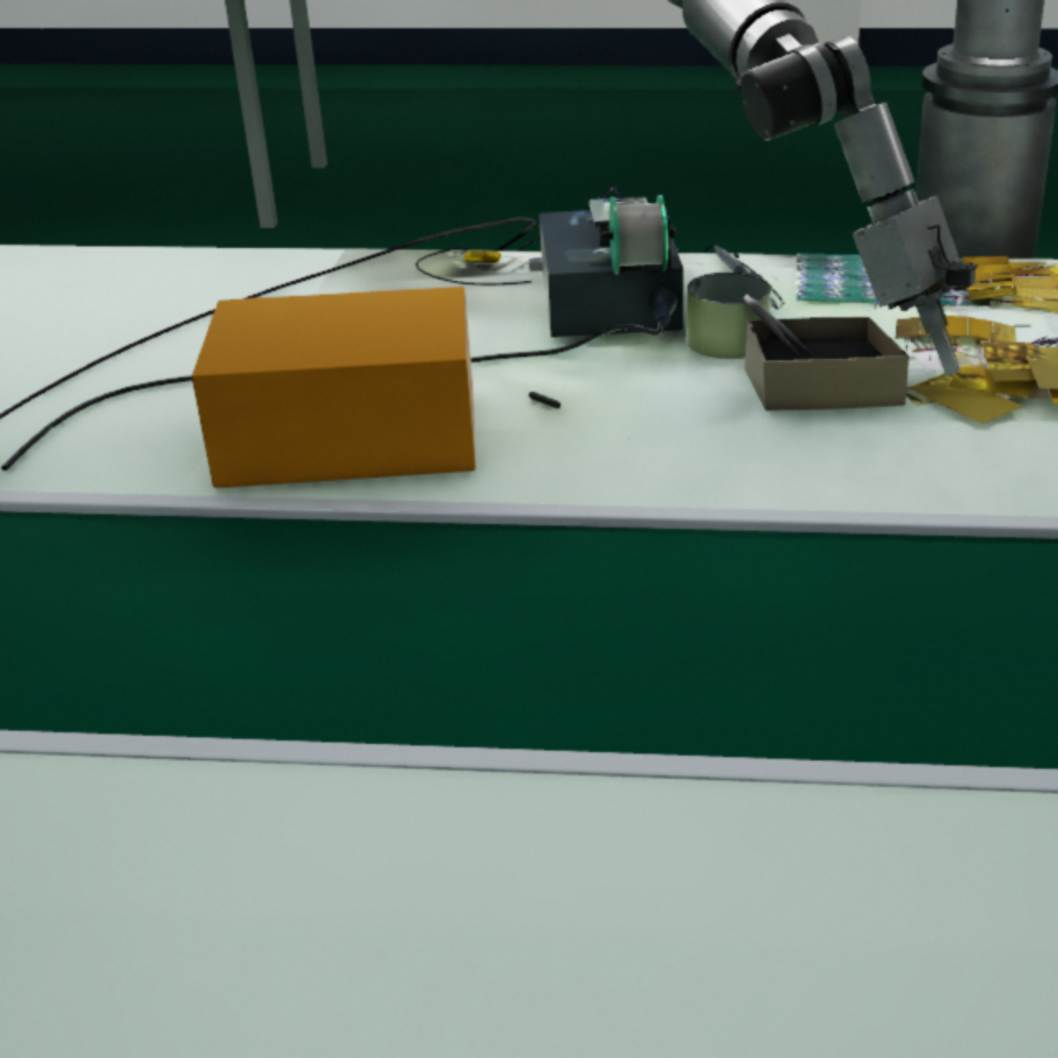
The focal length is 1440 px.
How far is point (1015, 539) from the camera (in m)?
1.189
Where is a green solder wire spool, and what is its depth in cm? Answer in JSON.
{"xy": [630, 248], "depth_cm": 145.8}
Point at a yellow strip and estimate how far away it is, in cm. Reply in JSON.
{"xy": [1012, 367], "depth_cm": 141.3}
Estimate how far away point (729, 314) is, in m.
1.458
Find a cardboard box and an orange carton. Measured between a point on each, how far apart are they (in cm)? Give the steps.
Cardboard box: at (845, 379), depth ≈ 136.5 cm
Orange carton: at (300, 422), depth ≈ 124.4 cm
Offset in the image plane ≈ 49.0 cm
Depth offset = 136.5 − 124.4 = 12.1 cm
Total distance = √(offset in the image plane² + depth offset²) = √(49.0² + 12.1²) = 50.5 cm
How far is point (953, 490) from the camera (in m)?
1.248
